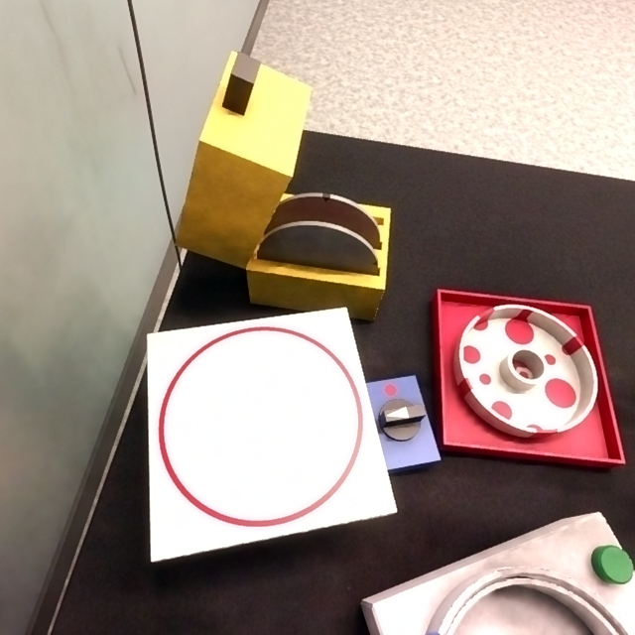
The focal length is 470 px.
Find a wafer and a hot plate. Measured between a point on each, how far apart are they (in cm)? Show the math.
Wafer: at (293, 247), depth ≈ 40.6 cm
Hot plate: at (311, 430), depth ≈ 31.4 cm
Offset across the image ≈ 13.8 cm
Depth offset = 40.6 − 31.4 = 9.2 cm
Straight-line distance = √(offset across the image² + depth offset²) = √(13.8² + 9.2²) = 16.6 cm
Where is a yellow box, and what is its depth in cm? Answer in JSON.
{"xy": [256, 168], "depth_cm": 31.1}
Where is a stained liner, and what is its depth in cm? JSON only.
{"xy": [569, 371], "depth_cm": 44.8}
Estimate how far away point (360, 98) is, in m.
1.78
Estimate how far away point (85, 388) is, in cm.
94.8
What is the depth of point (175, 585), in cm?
35.0
